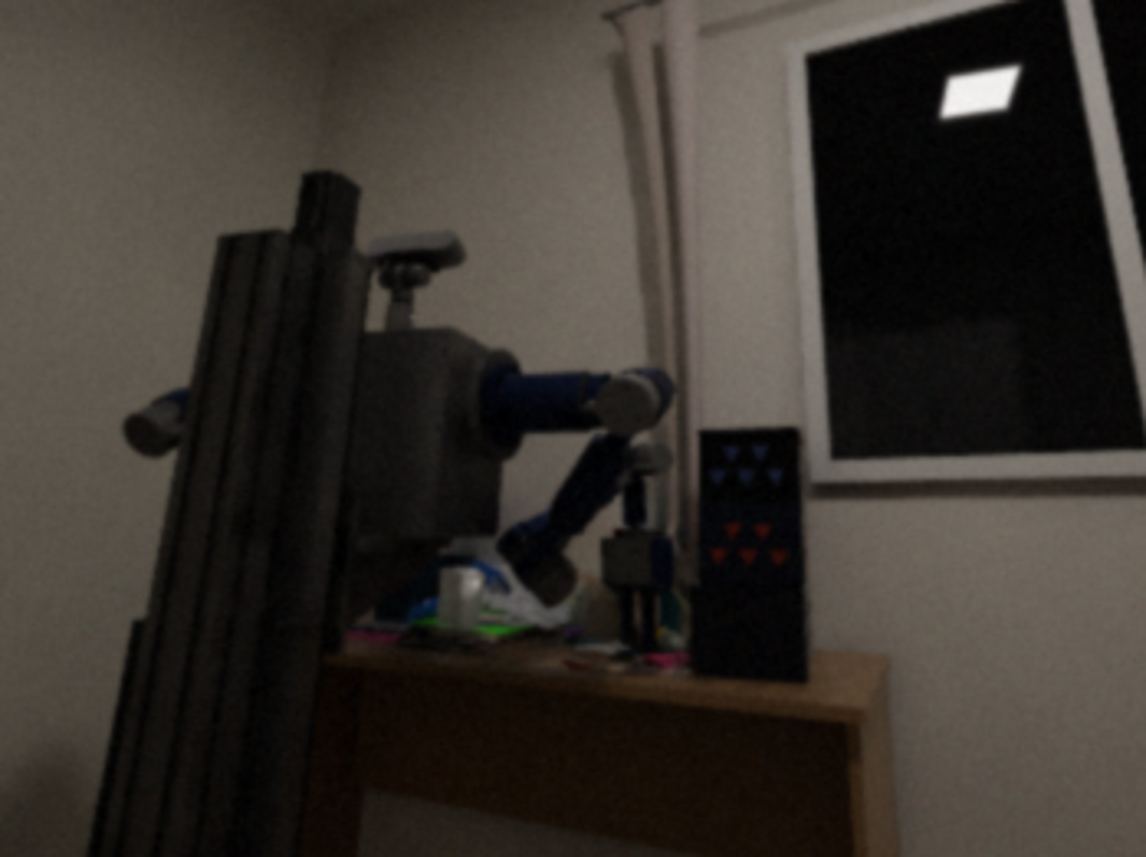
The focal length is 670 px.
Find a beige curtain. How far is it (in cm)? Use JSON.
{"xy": [687, 123], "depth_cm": 149.0}
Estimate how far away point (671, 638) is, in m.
1.176
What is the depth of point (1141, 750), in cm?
102.0
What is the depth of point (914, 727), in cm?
114.4
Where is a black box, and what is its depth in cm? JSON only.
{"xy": [704, 625], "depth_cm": 99.0}
